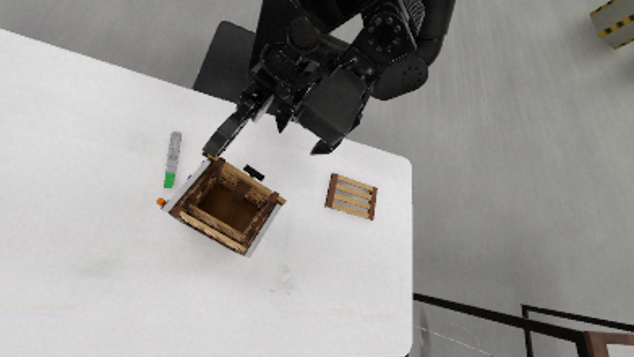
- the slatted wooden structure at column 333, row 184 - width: 0.104 m
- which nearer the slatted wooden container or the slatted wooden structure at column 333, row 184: the slatted wooden container
